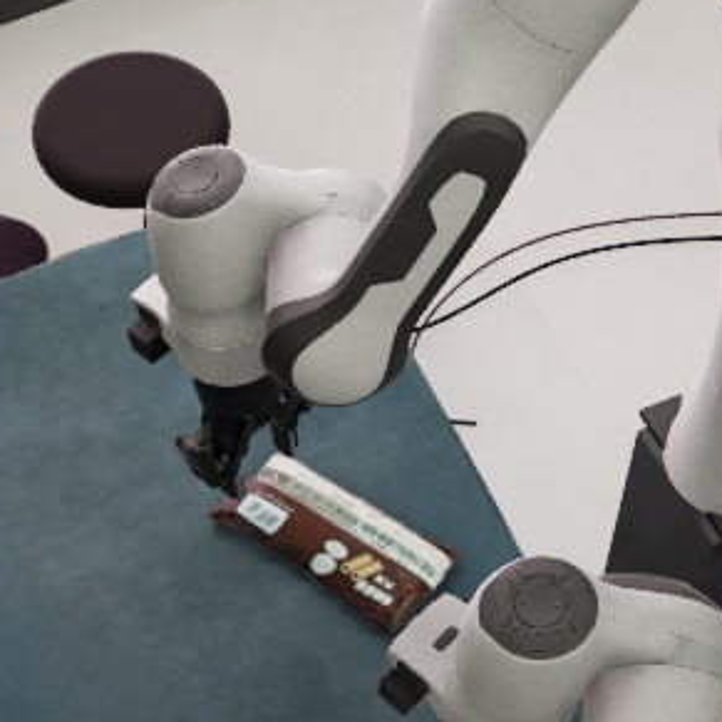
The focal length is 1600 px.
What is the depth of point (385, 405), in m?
1.531
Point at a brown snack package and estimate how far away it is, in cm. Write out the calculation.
Position in the image: (363, 564)
Edge pixels: (250, 479), (426, 596)
Size in pixels = √((426 − 250)² + (596 − 479)²) = 211 px
Real size ≈ 20.1 cm
Depth = focal length × real size / size in pixels = 1600 × 20.1 / 211 = 152.4 cm
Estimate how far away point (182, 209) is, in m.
1.094
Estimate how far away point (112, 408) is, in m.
1.535
